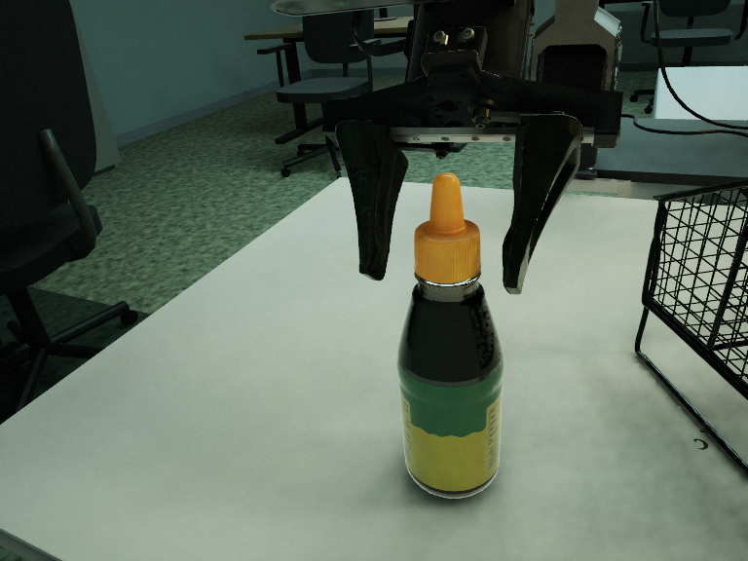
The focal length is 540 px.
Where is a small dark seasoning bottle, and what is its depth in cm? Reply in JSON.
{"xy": [437, 456], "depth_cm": 28.6}
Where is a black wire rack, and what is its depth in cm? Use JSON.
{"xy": [646, 297], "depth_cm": 38.2}
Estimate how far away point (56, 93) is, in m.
1.34
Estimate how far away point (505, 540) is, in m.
0.28
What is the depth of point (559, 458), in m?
0.33
